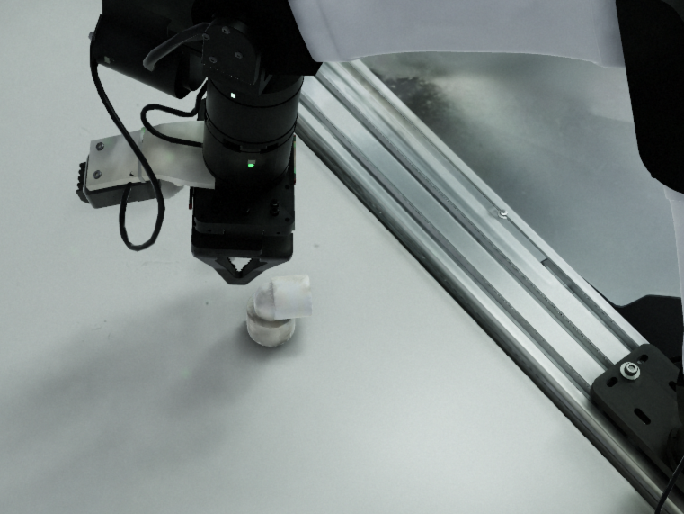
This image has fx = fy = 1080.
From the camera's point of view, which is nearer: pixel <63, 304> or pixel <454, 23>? pixel <454, 23>
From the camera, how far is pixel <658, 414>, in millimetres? about 818 millimeters
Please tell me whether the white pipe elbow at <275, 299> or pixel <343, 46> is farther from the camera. the white pipe elbow at <275, 299>
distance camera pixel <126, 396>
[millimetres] about 839 millimeters
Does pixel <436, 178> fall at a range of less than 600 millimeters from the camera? no
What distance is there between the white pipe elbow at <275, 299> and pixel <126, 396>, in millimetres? about 136 millimeters
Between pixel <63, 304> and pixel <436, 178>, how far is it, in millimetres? about 333 millimeters
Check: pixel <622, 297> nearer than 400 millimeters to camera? no
